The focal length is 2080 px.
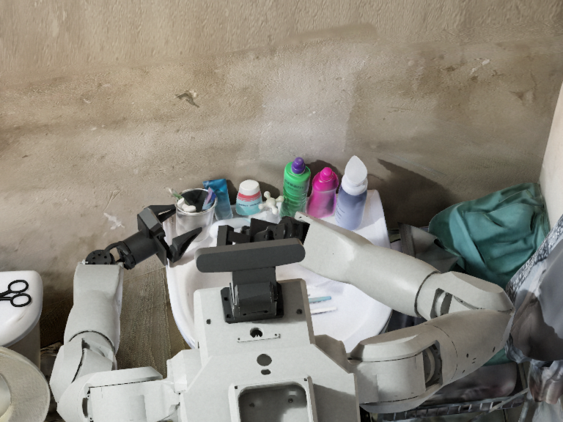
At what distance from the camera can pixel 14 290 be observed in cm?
431.6

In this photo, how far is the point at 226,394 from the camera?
320.7 centimetres

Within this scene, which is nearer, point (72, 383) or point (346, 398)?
point (346, 398)

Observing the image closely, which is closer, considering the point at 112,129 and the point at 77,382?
the point at 77,382

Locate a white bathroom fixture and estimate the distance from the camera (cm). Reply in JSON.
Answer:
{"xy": [21, 322], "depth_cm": 428.6}

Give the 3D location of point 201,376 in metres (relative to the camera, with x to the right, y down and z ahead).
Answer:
(-0.123, 0.257, 3.229)

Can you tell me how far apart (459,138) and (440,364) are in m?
0.838

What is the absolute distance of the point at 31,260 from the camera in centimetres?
446.1

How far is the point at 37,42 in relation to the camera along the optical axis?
12.249 feet

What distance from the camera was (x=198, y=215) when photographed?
165.82 inches

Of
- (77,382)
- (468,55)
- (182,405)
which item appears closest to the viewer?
(182,405)

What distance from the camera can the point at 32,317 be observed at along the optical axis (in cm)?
430.2

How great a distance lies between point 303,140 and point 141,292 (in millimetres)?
696

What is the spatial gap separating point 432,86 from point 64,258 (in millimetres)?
937

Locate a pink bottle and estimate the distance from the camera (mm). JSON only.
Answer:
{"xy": [321, 193], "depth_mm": 4241}

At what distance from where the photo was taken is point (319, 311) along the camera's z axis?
14.337ft

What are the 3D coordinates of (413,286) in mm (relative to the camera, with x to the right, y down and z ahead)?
(245, 139, 3856)

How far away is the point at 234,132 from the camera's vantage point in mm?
4099

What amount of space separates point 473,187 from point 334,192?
1.138 ft
